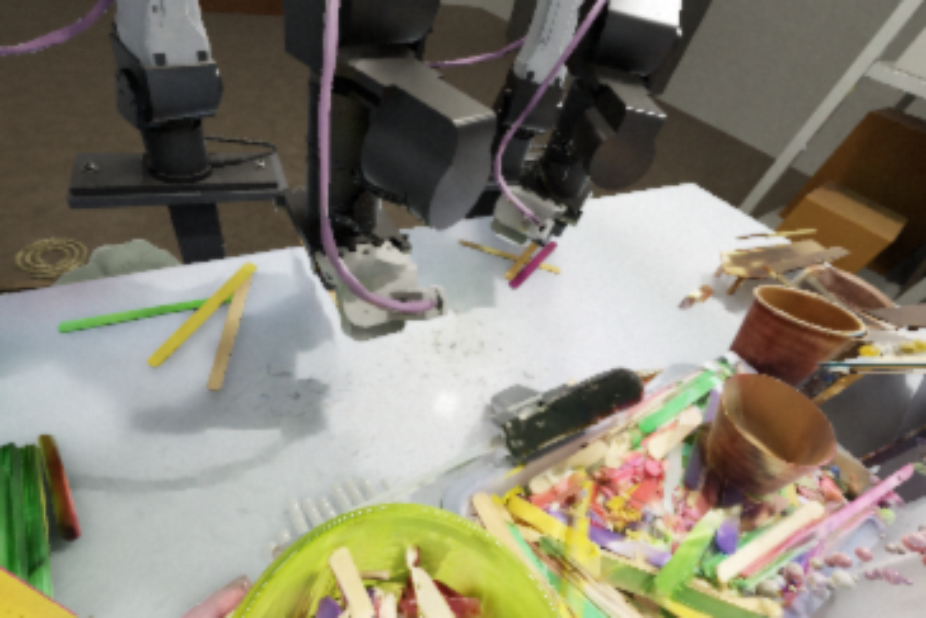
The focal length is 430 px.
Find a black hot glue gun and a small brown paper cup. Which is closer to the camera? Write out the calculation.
Black hot glue gun: pixel (560, 410), depth: about 27.3 cm
Small brown paper cup: pixel (777, 443), depth: about 32.4 cm
Compare the depths: 27.3 < 32.4
Closer: black hot glue gun
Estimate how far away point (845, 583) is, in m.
0.217
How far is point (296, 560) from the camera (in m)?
0.183
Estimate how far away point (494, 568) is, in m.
0.219
